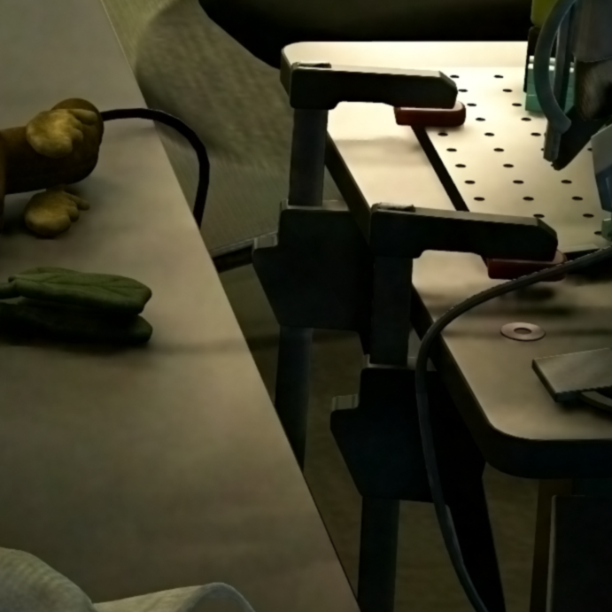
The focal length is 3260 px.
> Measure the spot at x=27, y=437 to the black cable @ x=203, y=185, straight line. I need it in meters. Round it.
roughly 0.5 meters
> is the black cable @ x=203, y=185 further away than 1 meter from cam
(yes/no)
yes
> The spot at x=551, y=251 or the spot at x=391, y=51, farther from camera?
the spot at x=391, y=51
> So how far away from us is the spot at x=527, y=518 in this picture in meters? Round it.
roughly 3.4 meters
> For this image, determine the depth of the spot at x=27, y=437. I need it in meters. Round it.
roughly 1.7 meters
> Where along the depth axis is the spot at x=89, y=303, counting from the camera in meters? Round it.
roughly 1.8 meters
